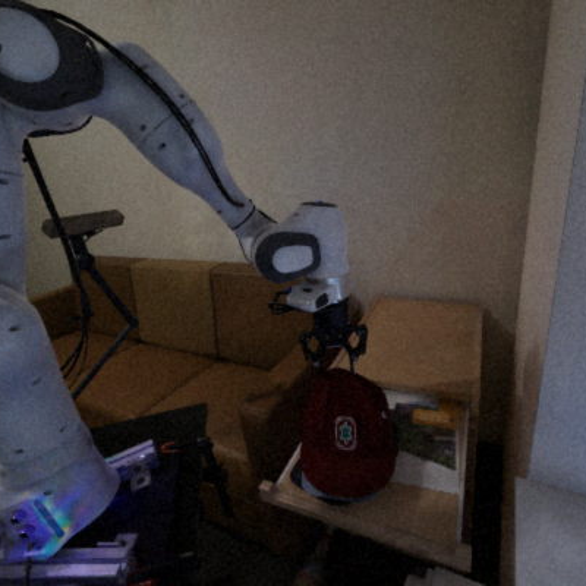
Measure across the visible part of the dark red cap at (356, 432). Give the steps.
Actual span ≈ 17.9 cm
Endpoints: (303, 432), (392, 432)
Span in pixels = 392 - 303 = 89 px
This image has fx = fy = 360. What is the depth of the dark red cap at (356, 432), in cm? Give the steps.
Depth = focal length · actual span / span in pixels = 360 · 17.9 / 89 = 72.4 cm
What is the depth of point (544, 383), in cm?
51.4
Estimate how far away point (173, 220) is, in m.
1.839
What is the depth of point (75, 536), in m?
0.599
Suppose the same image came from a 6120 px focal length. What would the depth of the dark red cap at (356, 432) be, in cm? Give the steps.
Depth = focal length · actual span / span in pixels = 6120 · 17.9 / 89 = 1230.9 cm
